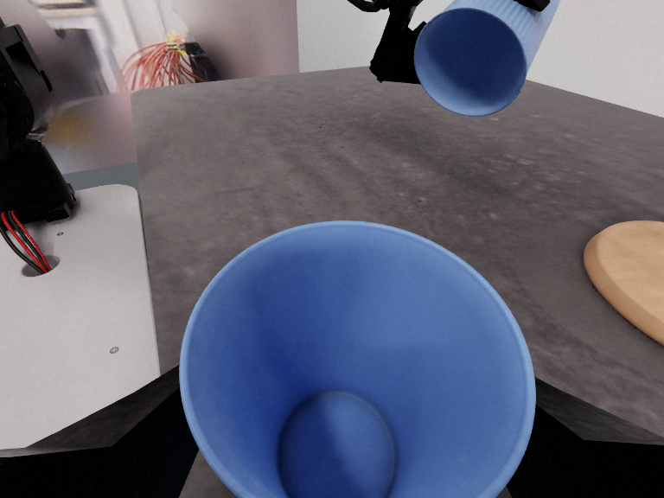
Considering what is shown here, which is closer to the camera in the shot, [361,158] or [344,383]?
[344,383]

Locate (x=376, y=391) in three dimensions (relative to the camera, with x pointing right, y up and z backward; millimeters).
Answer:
(22, -71, -163)

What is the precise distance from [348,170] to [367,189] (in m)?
0.046

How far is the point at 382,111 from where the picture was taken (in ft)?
1.782

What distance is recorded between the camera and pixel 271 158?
0.402m

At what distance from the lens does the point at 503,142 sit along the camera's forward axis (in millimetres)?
453

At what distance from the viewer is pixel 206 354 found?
8.4 centimetres

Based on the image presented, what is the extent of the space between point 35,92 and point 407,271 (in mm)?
321

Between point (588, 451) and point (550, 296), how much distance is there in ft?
0.669

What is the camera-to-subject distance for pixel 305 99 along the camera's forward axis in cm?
58.2

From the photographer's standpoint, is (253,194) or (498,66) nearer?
(498,66)

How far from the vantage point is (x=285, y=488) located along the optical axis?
0.143m

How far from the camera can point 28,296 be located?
0.779ft

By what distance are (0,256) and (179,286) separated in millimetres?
165

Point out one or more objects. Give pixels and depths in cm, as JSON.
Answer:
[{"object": "blue cup", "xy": [308, 371], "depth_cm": 15.9}]

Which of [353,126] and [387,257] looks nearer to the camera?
[387,257]

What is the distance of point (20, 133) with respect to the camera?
25.1 centimetres

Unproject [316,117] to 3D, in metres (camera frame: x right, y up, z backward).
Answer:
(-0.025, 0.209, -0.516)
